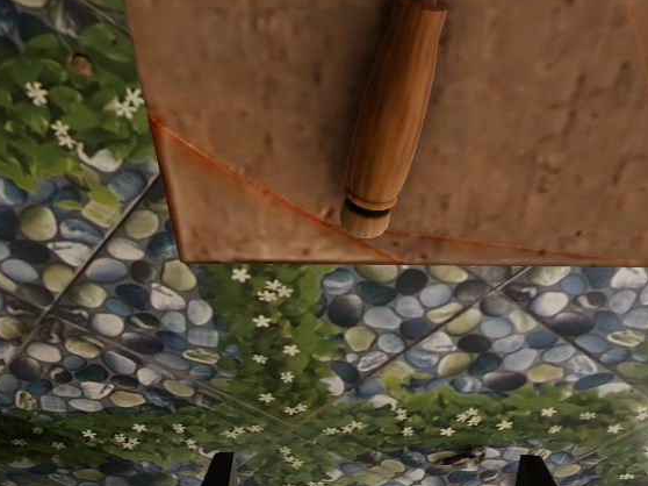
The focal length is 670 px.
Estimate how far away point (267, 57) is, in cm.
21.7
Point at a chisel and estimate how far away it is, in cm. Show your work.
Pixel: (407, 56)
Edges: (376, 55), (434, 71)
Size in pixels = sqrt((434 - 376)^2 + (71 - 55)^2) = 60 px
Actual size: about 1.8 cm
Depth = focal length * actual size / size in pixels = 670 * 1.8 / 60 = 20.1 cm
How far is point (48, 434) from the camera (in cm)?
103.5
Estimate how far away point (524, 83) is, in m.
0.222
